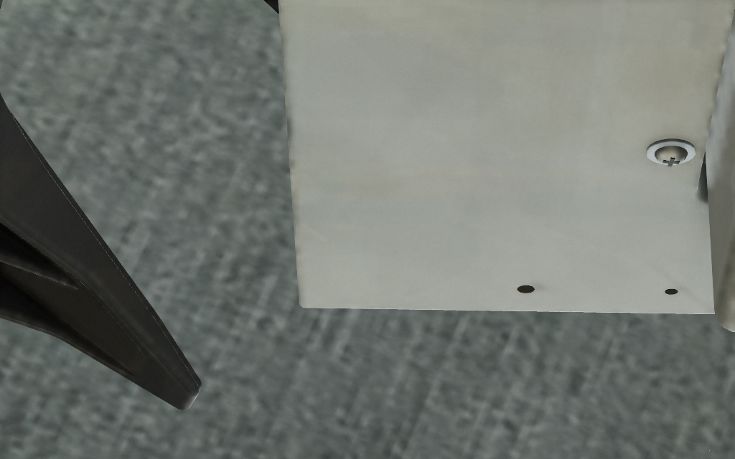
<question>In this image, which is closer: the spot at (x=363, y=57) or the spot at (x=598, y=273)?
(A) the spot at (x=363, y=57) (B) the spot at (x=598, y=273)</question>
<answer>(A) the spot at (x=363, y=57)</answer>
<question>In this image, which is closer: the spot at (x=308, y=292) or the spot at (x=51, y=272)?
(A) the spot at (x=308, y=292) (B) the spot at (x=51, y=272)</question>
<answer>(B) the spot at (x=51, y=272)</answer>
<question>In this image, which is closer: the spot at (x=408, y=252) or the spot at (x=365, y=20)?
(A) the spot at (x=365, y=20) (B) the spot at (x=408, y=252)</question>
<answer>(A) the spot at (x=365, y=20)</answer>
